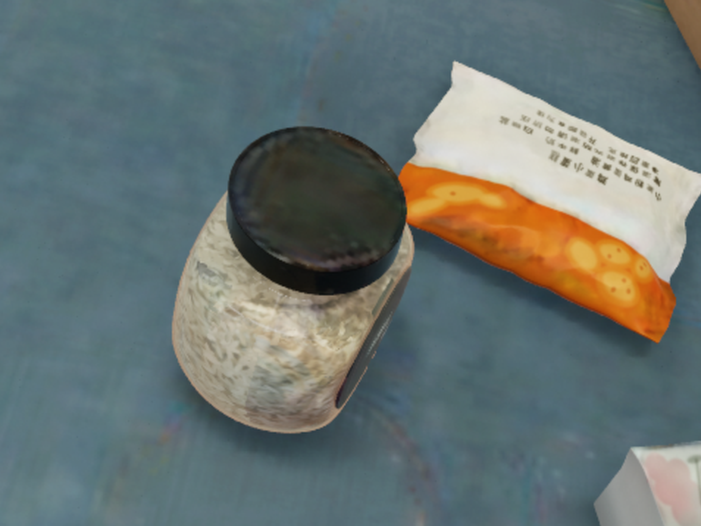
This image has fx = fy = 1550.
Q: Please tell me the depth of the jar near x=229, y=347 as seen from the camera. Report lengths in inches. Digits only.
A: 21
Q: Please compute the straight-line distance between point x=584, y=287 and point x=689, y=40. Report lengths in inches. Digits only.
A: 7
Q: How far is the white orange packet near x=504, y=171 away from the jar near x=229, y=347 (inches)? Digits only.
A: 7
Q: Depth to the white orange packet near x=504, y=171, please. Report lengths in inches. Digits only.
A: 26
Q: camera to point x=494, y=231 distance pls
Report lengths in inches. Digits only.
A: 26
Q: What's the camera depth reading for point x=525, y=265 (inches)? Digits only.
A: 25
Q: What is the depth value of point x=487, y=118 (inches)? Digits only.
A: 27
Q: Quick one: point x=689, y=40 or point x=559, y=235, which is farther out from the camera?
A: point x=689, y=40
